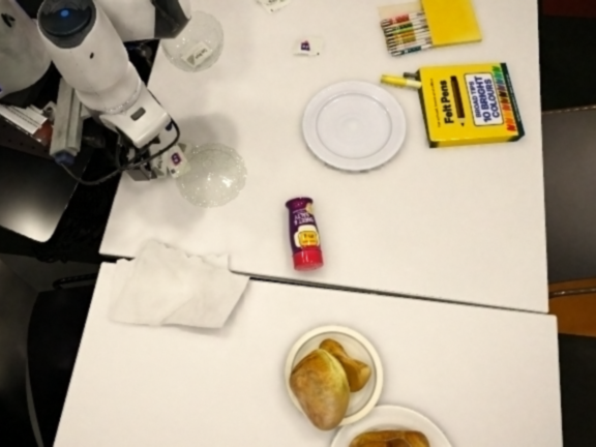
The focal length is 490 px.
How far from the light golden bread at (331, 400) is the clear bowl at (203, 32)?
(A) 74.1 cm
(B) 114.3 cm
(A)
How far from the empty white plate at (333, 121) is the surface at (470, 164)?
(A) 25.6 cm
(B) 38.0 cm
(A)
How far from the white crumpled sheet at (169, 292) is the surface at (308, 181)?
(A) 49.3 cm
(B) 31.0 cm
(B)
